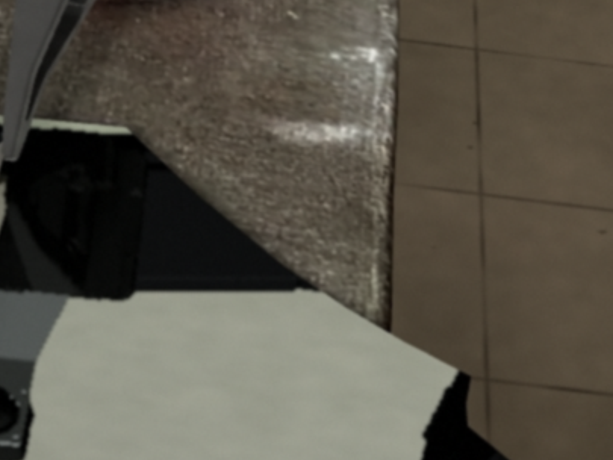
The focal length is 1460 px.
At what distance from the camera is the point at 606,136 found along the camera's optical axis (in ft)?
6.08

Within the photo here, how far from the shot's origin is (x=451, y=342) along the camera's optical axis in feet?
5.11

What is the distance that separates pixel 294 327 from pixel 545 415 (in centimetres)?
105.1

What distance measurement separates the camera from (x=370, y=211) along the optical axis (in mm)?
539

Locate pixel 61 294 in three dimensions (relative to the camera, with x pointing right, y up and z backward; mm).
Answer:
(-81, -21, -485)

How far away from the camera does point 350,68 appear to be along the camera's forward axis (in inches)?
23.75

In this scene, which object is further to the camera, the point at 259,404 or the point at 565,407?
the point at 565,407

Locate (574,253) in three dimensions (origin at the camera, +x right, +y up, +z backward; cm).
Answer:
(30.8, -2.7, -168.4)

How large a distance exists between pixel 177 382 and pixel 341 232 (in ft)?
0.32

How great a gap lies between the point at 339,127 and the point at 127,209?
0.10 meters

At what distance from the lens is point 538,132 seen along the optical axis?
1.85 metres

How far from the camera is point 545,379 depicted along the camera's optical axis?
5.026 ft

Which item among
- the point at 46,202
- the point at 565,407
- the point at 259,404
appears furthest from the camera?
the point at 565,407

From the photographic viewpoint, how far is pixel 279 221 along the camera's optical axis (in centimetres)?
52.9

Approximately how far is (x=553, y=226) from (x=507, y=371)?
0.818 feet

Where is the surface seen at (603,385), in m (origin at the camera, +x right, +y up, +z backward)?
(0.312, -0.163, -1.534)

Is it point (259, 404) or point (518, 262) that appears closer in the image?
point (259, 404)

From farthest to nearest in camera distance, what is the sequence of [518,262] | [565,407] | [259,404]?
[518,262] > [565,407] > [259,404]

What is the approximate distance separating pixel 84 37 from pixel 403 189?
115.4cm

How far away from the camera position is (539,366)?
1.54 metres

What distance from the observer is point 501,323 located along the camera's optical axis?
1.59 metres

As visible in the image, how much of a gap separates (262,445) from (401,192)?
50.96 inches
